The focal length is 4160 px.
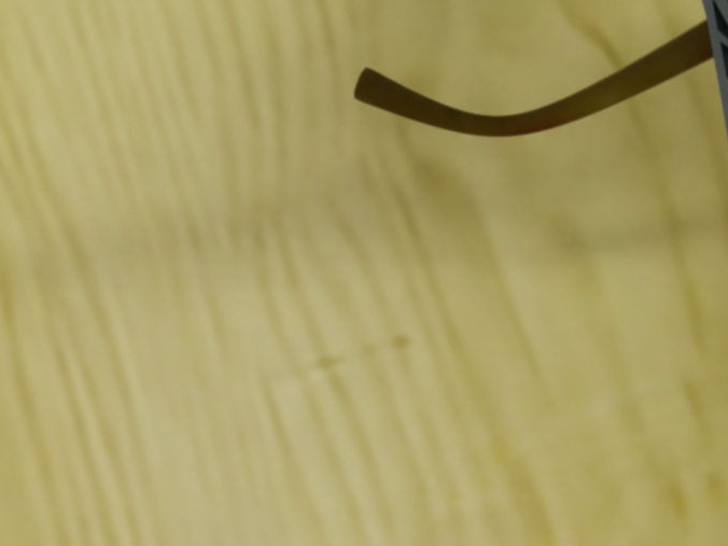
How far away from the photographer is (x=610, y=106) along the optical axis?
31.43 inches

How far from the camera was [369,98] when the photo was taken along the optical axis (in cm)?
84.4

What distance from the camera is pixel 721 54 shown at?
2.349 feet

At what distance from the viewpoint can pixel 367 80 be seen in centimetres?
84.5

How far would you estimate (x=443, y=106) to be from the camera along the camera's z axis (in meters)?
0.830

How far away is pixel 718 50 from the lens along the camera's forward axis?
2.349 ft

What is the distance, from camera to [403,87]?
0.838 metres

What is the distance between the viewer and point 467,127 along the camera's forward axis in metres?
0.824
